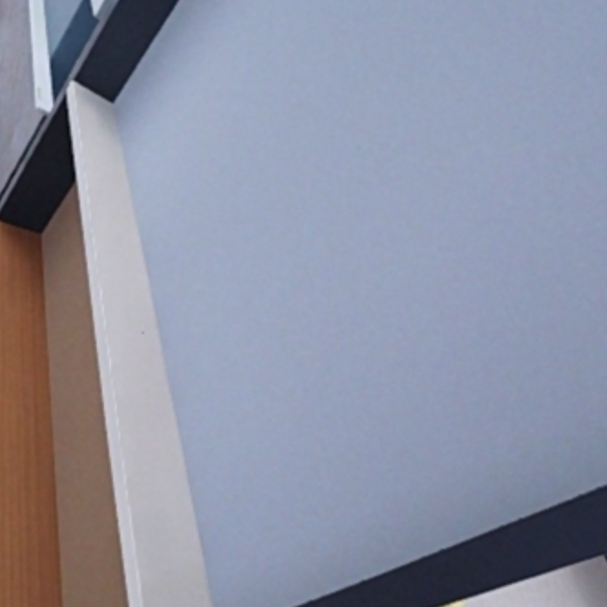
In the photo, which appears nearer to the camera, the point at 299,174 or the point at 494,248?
the point at 494,248

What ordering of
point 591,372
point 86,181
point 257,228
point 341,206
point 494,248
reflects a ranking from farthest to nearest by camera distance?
point 86,181 > point 257,228 > point 341,206 > point 494,248 > point 591,372

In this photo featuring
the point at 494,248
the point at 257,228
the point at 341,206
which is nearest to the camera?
the point at 494,248

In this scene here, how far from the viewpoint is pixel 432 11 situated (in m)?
0.16

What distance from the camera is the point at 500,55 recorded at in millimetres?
139

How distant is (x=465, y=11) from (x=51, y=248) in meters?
0.33

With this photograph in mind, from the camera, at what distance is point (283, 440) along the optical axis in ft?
0.52

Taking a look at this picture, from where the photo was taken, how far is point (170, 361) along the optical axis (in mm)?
215

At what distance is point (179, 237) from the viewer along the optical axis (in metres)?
0.23

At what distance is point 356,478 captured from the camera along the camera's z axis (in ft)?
0.45

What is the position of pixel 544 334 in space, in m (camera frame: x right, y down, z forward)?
(0.058, 0.008, 0.112)

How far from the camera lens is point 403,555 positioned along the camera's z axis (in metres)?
0.12

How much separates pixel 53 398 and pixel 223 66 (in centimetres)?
22.8

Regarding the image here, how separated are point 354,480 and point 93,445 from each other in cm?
18.2

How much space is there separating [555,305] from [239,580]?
13.4 centimetres

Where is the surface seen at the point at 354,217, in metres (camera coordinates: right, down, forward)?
(0.017, -0.028, 0.161)

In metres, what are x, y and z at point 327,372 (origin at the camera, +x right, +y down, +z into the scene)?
(0.008, 0.023, 0.153)

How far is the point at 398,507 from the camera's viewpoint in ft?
0.41

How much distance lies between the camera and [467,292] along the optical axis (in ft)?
0.42

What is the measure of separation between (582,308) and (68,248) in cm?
33.8

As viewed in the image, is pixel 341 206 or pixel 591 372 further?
pixel 341 206

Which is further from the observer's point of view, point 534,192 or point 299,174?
point 299,174
